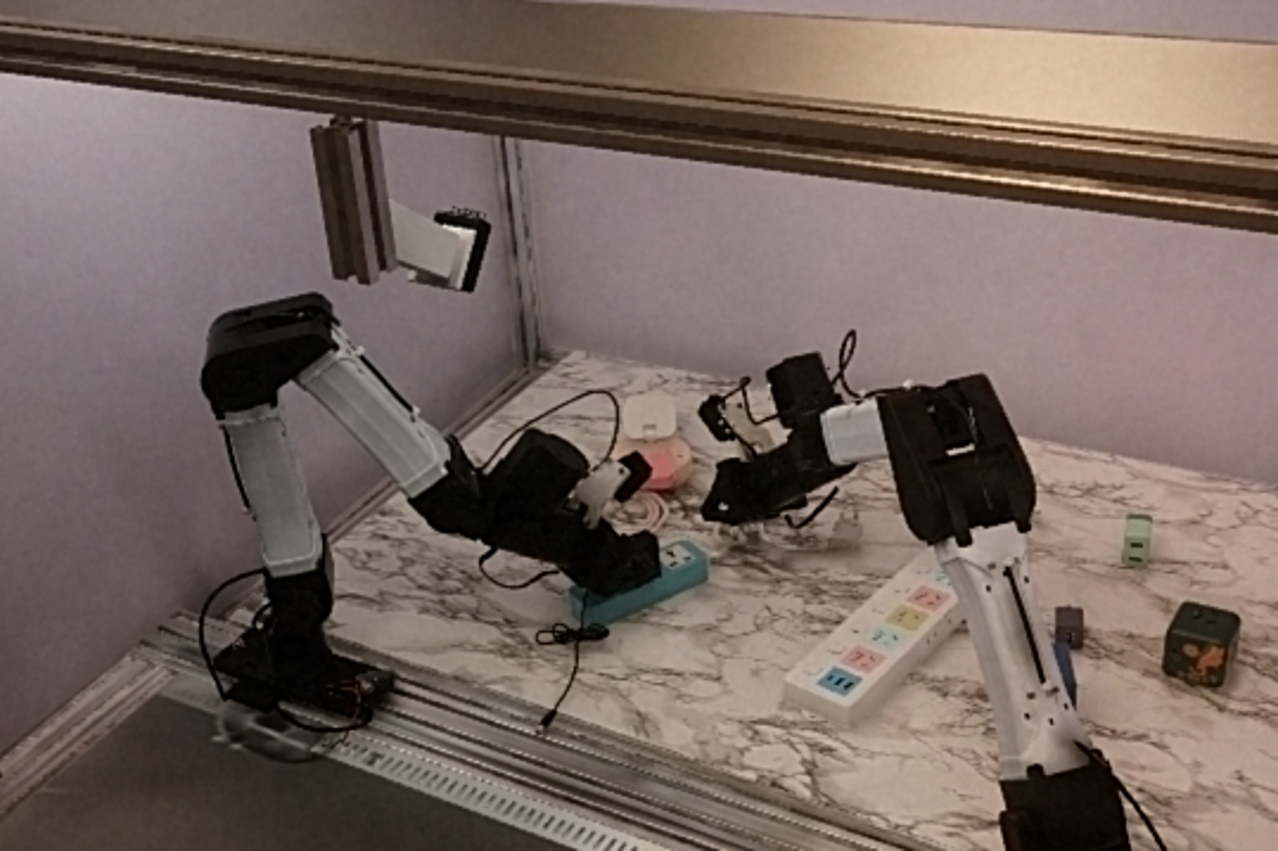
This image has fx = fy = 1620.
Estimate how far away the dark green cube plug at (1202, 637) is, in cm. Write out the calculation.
Physical size ≈ 7.4 cm
Opposite edges: (1191, 682), (1210, 607)
Apparent size = √((1210 − 1191)² + (682 − 607)²) = 77 px
Distance from the camera = focal length × physical size ÷ apparent size = 1620 × 7.4 ÷ 77 = 155.7 cm
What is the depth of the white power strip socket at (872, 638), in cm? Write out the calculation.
Physical size ≈ 8.5 cm
Opposite edges: (851, 615), (905, 675)
Apparent size = √((905 − 851)² + (675 − 615)²) = 81 px
Distance from the camera = focal length × physical size ÷ apparent size = 1620 × 8.5 ÷ 81 = 170.0 cm
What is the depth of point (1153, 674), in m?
1.585
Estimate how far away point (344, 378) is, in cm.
151.5
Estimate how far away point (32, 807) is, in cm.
158.6
